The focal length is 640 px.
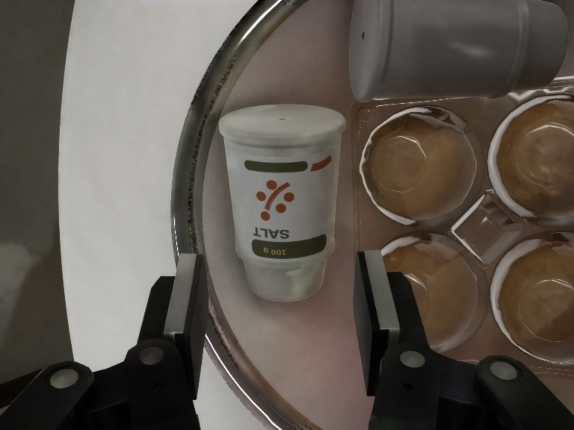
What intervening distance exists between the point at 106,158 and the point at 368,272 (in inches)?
8.13

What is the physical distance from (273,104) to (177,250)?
0.217 ft

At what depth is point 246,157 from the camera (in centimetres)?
21.5

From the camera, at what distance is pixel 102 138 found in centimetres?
33.4

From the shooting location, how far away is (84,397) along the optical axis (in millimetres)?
130

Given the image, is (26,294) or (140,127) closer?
(140,127)

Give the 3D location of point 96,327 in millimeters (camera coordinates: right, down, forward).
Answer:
(-99, 58, 332)

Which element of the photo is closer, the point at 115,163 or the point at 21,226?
the point at 115,163

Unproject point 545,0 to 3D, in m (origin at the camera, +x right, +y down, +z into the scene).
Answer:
(0.092, -0.076, 0.227)

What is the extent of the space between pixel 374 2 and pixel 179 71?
0.470ft

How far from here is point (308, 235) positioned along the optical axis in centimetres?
22.6

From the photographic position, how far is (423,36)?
20.1cm

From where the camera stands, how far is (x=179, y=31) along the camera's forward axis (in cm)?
32.2

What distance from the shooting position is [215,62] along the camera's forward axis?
233 millimetres

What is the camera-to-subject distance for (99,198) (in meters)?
0.333

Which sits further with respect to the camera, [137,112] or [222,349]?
[137,112]

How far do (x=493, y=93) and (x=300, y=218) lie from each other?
7.9 cm

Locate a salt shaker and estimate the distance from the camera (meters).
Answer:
(297, 179), 0.215 meters
